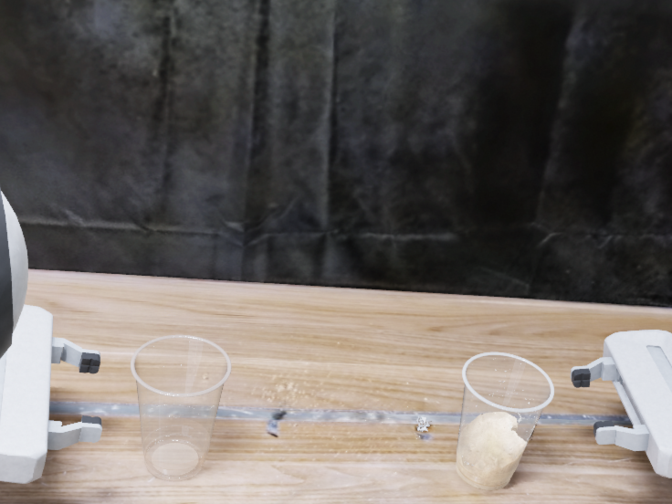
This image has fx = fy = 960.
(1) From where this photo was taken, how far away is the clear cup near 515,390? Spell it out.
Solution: one thousand sixteen millimetres
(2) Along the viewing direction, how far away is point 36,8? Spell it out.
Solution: one thousand seventy-one millimetres
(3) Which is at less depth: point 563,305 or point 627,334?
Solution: point 627,334
